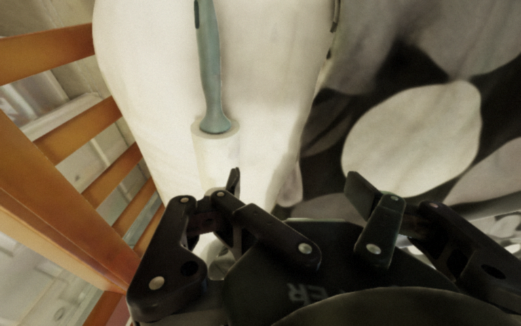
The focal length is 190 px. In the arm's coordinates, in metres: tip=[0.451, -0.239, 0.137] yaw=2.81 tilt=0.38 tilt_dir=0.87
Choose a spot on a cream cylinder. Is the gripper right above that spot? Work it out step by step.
Cream cylinder: at (216, 166)
Where the gripper would land: (292, 116)
Offset right in the image ≈ -0.088 m
Offset up in the image ≈ -0.055 m
Image right, in the arm's axes = (cos(yaw), sin(yaw)) = (cos(2.81), sin(2.81)) = (-0.946, 0.326)
Image up, in the arm's axes = (-sin(yaw), cos(yaw)) = (-0.326, -0.946)
Move = offset right × image right + offset up × image up = -0.088 × (-0.946, 0.326) + (-0.055) × (-0.326, -0.946) = (0.101, 0.023) m
Target = tip + move = (0.451, -0.239) + (0.101, 0.023) = (0.552, -0.216) m
Length of the move = √(0.101² + 0.023²) = 0.104 m
Lined up (within 0.02 m)? 0.104 ≥ 0.02, so no
